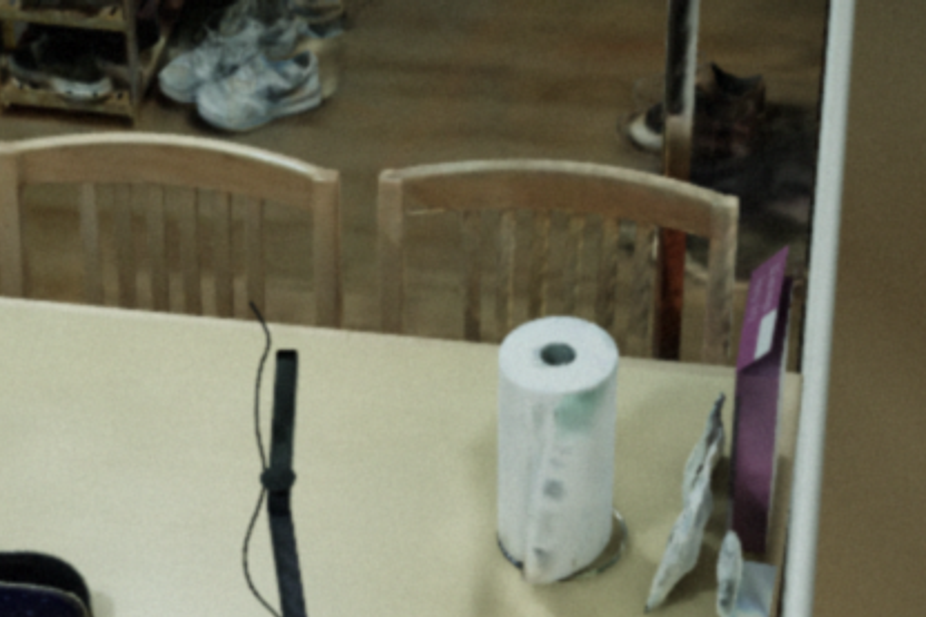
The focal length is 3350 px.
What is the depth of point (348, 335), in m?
4.316
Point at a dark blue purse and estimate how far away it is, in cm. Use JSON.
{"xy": [7, 595], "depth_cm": 384.2}
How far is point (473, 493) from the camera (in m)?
4.094
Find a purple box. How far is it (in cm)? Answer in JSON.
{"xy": [746, 502], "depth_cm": 394.9}
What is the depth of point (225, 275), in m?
4.542
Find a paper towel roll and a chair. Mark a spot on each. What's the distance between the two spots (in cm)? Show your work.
Paper towel roll: pixel (570, 526), depth ≈ 392.0 cm
Chair: pixel (127, 154), depth ≈ 446.1 cm
Gap across the image ≈ 74.1 cm
Depth gap = 446.1 - 392.0 = 54.1 cm
Total distance = √(gap across the image² + depth gap²) = √(74.1² + 54.1²) = 91.7 cm
